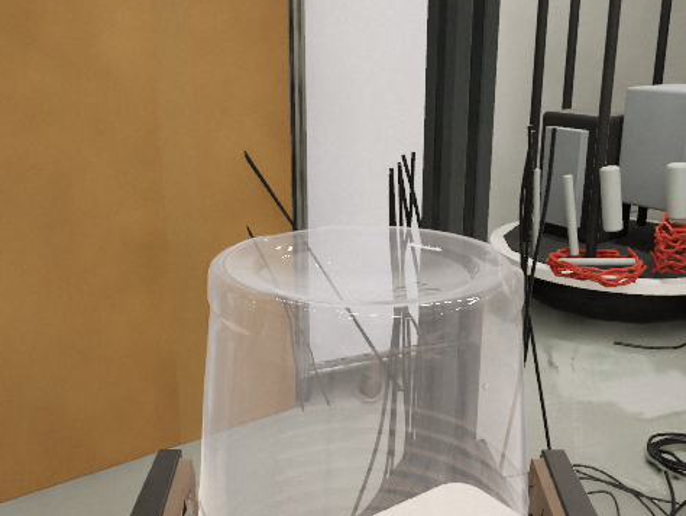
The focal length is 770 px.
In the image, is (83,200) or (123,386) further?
(123,386)

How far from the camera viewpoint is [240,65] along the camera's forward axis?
1.783m

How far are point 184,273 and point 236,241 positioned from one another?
152mm

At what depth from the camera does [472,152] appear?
1.219 meters

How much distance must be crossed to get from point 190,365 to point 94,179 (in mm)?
519

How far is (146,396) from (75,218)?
46.9 cm

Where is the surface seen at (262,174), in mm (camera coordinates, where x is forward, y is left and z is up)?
(1883, 196, 203)

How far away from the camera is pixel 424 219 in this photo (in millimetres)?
1266

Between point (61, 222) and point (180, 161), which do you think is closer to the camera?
point (61, 222)

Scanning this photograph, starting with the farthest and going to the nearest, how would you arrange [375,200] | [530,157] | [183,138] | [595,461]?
1. [375,200]
2. [595,461]
3. [183,138]
4. [530,157]

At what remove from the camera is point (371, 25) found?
192.0 centimetres

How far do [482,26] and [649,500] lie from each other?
1133 mm

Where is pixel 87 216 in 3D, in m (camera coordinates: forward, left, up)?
(1.653, 0.547, 0.088)

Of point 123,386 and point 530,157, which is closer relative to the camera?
point 530,157

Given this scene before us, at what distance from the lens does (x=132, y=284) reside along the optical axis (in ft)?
5.738

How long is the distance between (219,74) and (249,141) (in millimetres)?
172

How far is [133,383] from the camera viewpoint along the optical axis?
1.808m

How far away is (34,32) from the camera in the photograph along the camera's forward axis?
150.7 centimetres

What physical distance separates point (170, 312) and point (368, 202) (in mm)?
594

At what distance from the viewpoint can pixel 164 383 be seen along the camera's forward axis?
6.087ft

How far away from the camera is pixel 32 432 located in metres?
1.690

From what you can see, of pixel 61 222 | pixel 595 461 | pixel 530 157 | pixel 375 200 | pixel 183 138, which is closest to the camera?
pixel 530 157

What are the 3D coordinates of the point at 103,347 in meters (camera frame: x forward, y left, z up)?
(1.742, 0.542, -0.201)
